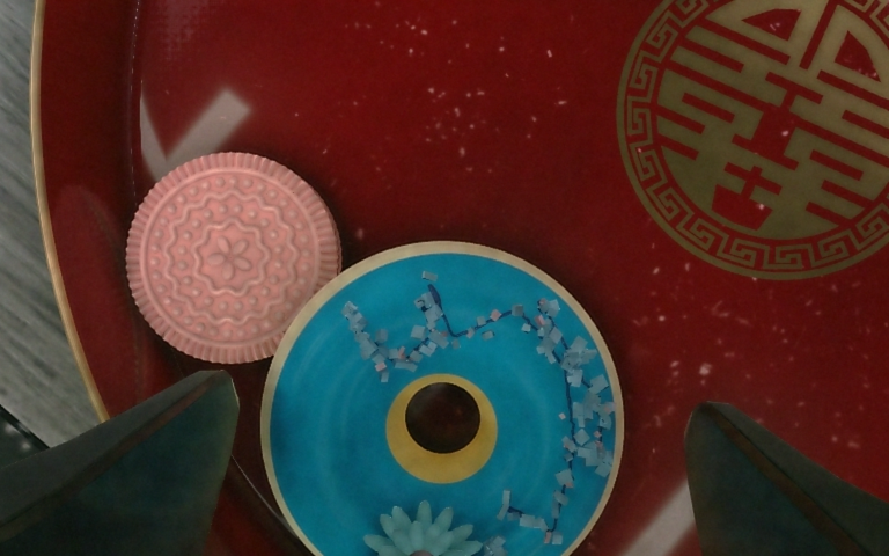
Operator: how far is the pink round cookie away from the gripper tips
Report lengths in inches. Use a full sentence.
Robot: The gap between the jaw tips and the pink round cookie is about 2.4 inches.
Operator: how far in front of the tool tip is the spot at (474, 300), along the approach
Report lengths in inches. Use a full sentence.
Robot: The forward distance from the fingertips along the gripper's pointing direction to the spot at (474, 300) is 0.6 inches.
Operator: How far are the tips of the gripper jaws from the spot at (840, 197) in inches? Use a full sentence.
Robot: Measured from the fingertips, the spot at (840, 197) is 3.9 inches away.
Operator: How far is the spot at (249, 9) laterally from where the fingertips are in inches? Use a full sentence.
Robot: Compared with the fingertips, the spot at (249, 9) sits off to the side by 1.9 inches left.
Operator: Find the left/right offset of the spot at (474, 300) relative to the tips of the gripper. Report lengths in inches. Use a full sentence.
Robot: I need to move sideways to line up with the spot at (474, 300), and the move is 0.1 inches right.
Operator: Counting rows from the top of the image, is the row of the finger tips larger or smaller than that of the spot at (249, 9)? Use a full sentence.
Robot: The row number is larger for the finger tips.
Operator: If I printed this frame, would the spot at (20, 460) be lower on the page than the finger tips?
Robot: Yes.
